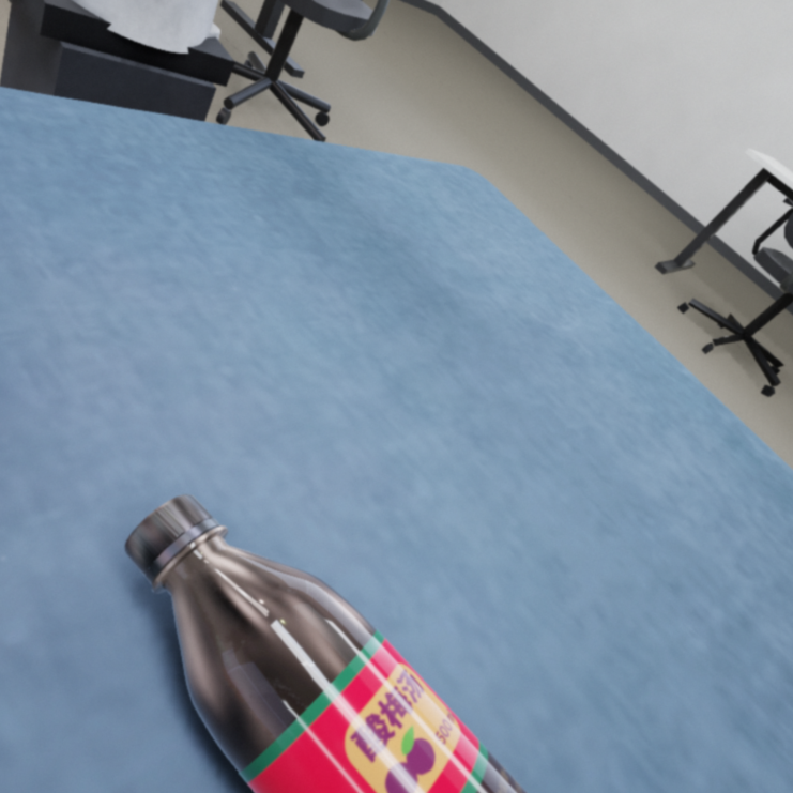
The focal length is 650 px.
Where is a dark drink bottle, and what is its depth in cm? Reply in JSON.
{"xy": [278, 645], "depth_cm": 19.6}
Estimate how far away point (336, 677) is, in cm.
19.4
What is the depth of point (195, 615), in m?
0.208
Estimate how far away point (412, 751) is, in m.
0.189
